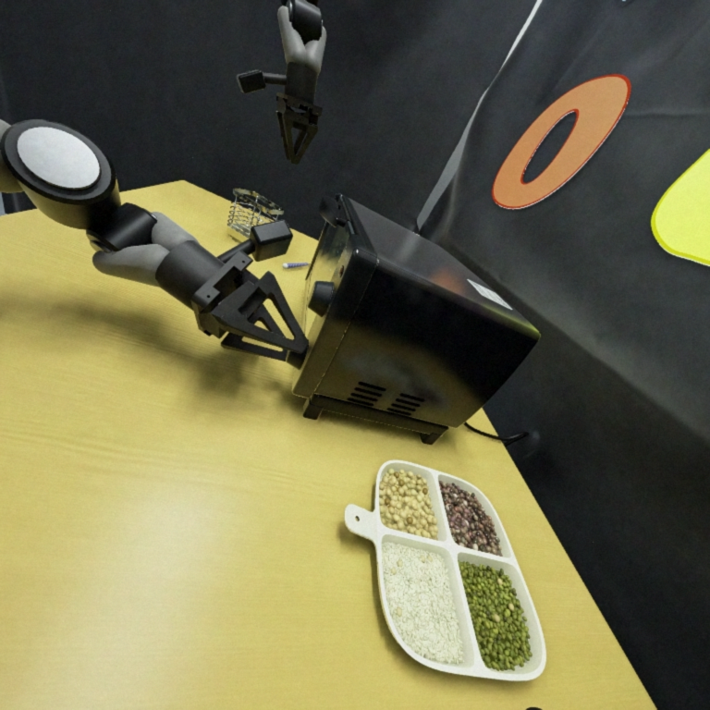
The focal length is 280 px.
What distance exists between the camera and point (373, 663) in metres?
0.193

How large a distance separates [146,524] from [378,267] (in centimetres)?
26.3

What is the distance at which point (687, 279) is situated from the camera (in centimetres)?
39.5

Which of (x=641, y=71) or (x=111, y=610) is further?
(x=641, y=71)

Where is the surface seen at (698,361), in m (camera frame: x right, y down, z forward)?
(0.430, 0.009, 0.346)

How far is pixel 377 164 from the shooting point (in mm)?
1110

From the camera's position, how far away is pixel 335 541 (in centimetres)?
24.3

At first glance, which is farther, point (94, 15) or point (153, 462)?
point (94, 15)

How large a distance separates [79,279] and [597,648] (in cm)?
70.3

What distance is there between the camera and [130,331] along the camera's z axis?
1.054 ft

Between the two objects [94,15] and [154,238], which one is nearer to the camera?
[154,238]

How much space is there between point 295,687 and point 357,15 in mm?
1574

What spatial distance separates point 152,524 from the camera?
7.83 inches

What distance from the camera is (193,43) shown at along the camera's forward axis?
1.022 metres

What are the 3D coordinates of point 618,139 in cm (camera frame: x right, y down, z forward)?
(53.8, -44.2, 56.6)

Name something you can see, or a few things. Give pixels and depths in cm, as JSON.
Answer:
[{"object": "wire cutlery holder", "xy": [233, 231], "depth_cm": 64.1}, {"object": "electric oven", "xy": [440, 325], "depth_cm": 27.6}]

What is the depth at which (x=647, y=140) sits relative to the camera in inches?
20.32

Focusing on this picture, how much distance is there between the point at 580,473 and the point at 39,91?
7.192 ft
